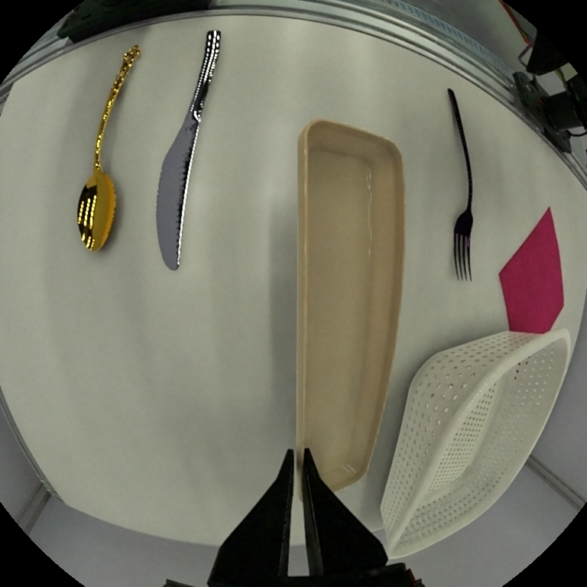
**What depth does the camera see the black fork at column 464, row 222 at?**
7.5 in

**What depth does the camera see the gold utensil at column 102, row 189 at?**
5.7 in

**What depth does the camera see the white plastic basket at column 399, row 507 at?**
7.1 in

**What depth does the camera see the magenta napkin at column 528, row 299 at?**
9.1 in

**What depth does the camera see the beige utensil tray at column 331, row 195 at?**
3.9 in

**What depth does the camera see the silver knife at column 185, row 144 at?**
5.9 in

